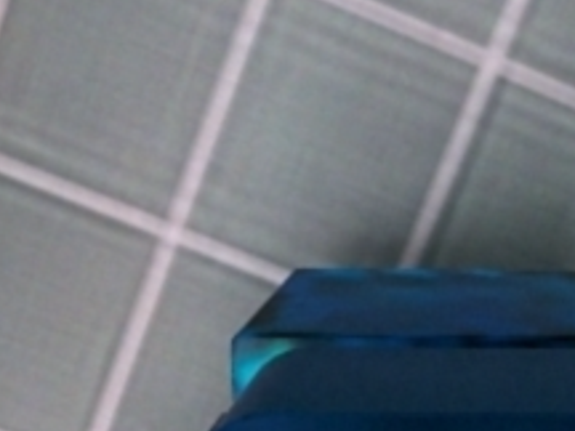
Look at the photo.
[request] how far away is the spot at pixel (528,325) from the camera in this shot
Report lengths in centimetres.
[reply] ~12.6 centimetres
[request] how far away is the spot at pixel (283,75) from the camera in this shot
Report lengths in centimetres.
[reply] ~17.8 centimetres
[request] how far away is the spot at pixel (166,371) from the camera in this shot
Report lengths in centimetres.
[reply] ~19.1 centimetres
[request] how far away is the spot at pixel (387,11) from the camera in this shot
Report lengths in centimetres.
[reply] ~17.3 centimetres
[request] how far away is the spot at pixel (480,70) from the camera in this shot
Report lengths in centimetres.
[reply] ~17.1 centimetres
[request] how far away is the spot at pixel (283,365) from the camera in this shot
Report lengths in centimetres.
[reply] ~11.9 centimetres
